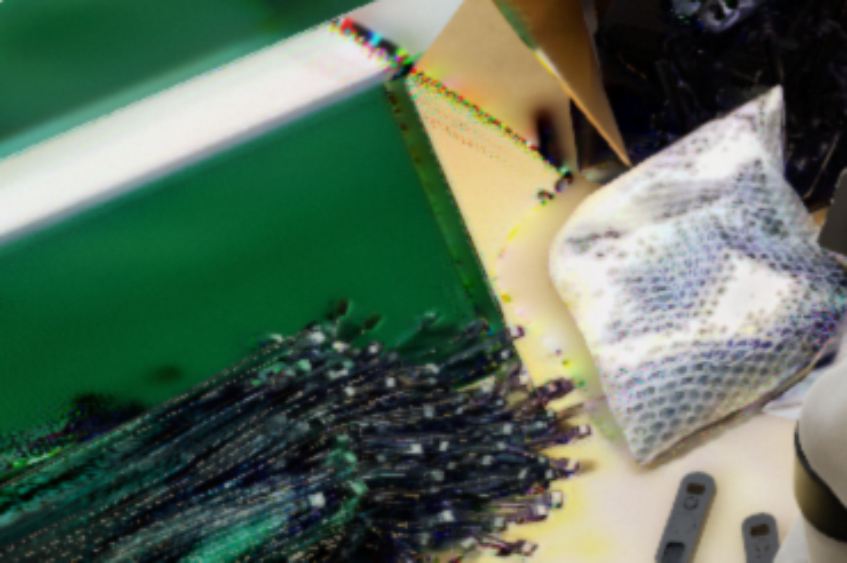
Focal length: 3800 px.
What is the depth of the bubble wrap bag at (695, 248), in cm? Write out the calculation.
Real span: about 22.1 cm
Opposite edges: (650, 156), (770, 397)
Span in the image = sqrt((770 - 650)^2 + (397 - 156)^2) = 269 px
Distance = focal length * real span / span in the image = 3800 * 22.1 / 269 = 312.2 cm
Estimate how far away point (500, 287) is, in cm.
311.5
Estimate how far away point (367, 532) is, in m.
2.905
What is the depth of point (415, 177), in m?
3.241
